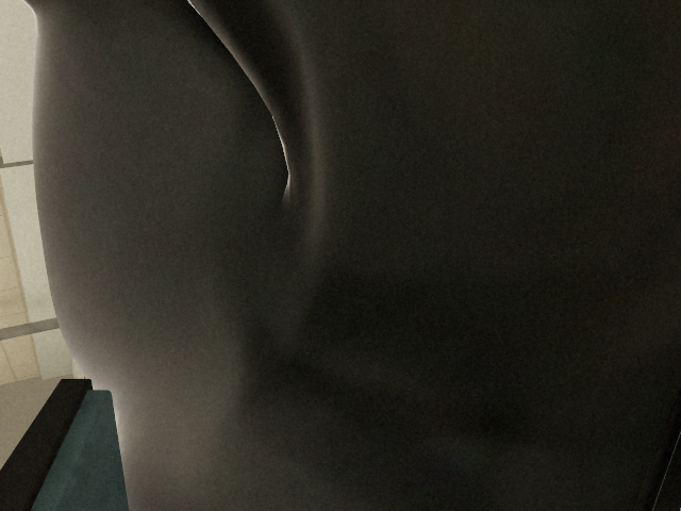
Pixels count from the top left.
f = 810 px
Point [235, 254] appears at a camera distance of 147 millimetres.
Between point [218, 282] and point [86, 258], the one lying at greater depth is point [86, 258].
Of point [438, 181] and point [284, 308], the one in front from the camera's view is point [438, 181].
Going straight from point [335, 338] to point [438, 181] covers 30 millimetres.
The Euclidean distance from point [218, 282] to point [284, 308] measures 24 millimetres.
